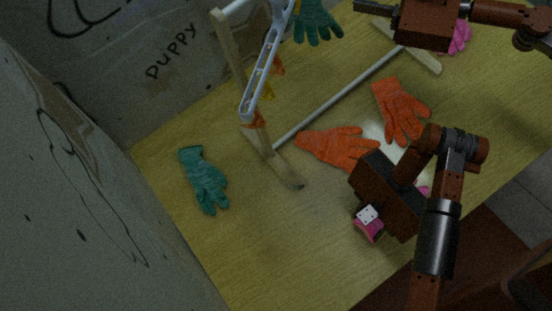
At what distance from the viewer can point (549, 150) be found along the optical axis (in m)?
1.722

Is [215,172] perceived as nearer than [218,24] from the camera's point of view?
No

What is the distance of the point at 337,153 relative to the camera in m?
1.025

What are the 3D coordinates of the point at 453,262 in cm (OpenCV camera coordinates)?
(24.7, 14.9, 64.4)

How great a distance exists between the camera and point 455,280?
1.337 metres

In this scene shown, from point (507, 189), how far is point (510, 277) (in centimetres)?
107.3

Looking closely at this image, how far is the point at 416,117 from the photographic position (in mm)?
1037

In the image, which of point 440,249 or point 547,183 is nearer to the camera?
point 440,249

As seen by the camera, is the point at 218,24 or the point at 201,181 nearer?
the point at 218,24

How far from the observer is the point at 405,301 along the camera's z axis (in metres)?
1.334

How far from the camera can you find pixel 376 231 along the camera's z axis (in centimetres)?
92.9

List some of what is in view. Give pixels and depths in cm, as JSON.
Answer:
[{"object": "white plastic hanger", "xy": [278, 18], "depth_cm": 73.8}, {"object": "teal glove", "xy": [205, 185], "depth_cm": 103.6}, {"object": "clothes rack", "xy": [255, 140], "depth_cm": 106.9}, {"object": "orange glove", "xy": [337, 151], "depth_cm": 102.6}]

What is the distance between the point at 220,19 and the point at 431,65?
616 mm

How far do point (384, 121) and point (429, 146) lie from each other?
359mm

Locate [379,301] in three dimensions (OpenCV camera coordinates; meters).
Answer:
(0.302, 0.426, 1.344)

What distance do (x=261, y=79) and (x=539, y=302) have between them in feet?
1.682

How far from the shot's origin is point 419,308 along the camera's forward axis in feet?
2.067

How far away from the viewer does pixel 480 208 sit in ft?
4.613
